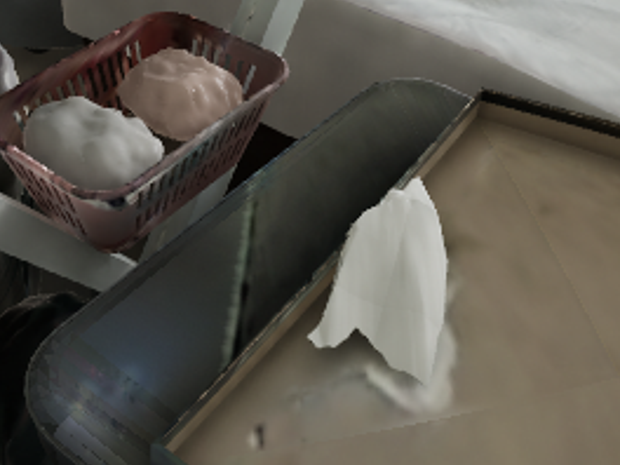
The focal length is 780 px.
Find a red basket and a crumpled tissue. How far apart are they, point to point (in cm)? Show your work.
Red basket: at (92, 224), depth ≈ 47.9 cm
Crumpled tissue: at (402, 313), depth ≈ 44.2 cm
Gap in the image plane ≈ 19.3 cm
Depth gap = 47.9 - 44.2 = 3.7 cm
Total distance = √(gap in the image plane² + depth gap²) = √(19.3² + 3.7²) = 19.7 cm
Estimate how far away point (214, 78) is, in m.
0.541
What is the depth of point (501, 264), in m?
0.483
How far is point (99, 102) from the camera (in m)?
0.574
